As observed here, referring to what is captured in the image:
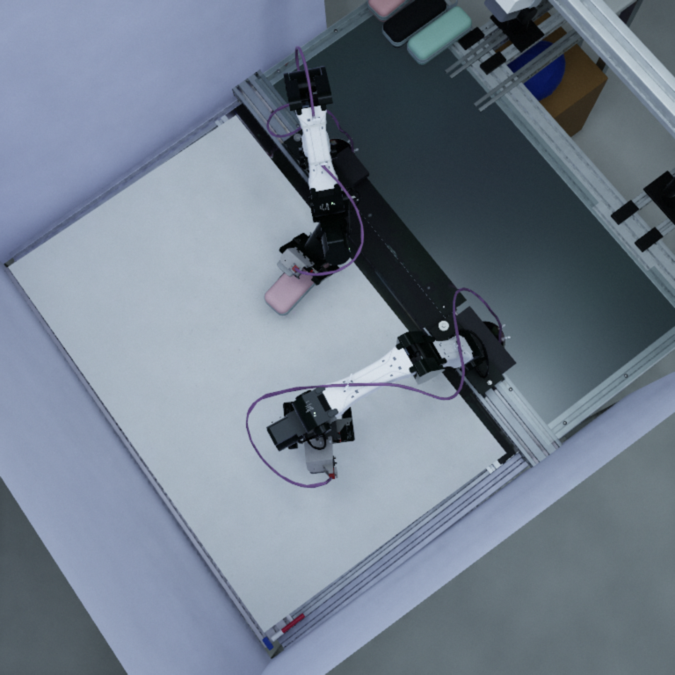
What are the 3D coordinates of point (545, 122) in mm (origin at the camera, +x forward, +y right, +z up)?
(2280, 536, 554)

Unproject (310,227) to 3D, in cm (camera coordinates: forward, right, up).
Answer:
(224.0, -6.8, 27.9)

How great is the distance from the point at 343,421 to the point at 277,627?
1.760 feet

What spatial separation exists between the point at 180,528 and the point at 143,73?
107.3cm

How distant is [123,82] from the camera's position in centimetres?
200.3

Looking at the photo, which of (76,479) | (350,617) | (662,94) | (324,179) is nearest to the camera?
(662,94)

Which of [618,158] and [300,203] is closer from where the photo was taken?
[300,203]

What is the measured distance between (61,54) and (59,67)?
0.037m

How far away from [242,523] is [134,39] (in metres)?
1.116

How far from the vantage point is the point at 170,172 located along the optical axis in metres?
2.287

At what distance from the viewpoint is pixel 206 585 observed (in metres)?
1.975

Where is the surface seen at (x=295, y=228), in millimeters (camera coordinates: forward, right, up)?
(2241, -106, 275)

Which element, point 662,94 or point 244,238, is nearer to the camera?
point 662,94

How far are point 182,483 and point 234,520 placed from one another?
0.504ft

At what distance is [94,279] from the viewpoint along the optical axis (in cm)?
223.3

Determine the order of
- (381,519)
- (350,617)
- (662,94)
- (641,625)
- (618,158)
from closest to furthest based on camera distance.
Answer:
1. (662,94)
2. (350,617)
3. (381,519)
4. (641,625)
5. (618,158)

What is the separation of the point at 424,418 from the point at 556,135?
0.810 meters

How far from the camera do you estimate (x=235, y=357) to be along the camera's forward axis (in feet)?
7.140

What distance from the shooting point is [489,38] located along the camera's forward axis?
2.329m

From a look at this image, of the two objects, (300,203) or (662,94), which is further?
(300,203)

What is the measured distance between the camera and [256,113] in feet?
7.599

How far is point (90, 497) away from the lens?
61.98 inches

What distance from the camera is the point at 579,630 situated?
8.955 ft
